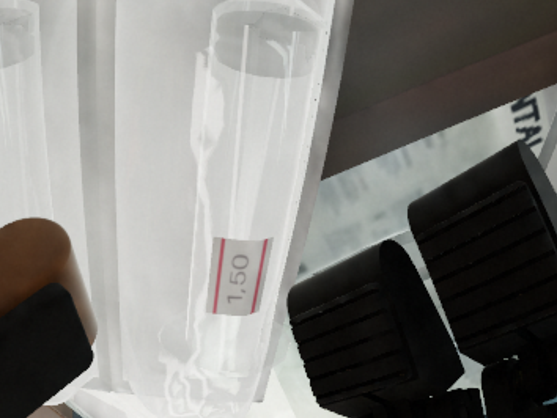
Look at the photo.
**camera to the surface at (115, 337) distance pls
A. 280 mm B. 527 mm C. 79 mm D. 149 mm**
D.

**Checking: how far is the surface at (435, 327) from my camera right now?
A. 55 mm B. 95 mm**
B.

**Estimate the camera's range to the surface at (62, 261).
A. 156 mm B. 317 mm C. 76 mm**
C.

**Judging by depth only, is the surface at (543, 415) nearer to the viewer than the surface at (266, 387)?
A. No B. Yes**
B.

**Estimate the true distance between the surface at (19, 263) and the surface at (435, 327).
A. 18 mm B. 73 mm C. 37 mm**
B.

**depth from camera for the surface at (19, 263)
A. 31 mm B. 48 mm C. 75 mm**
C.

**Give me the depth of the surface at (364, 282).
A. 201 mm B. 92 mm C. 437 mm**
B.

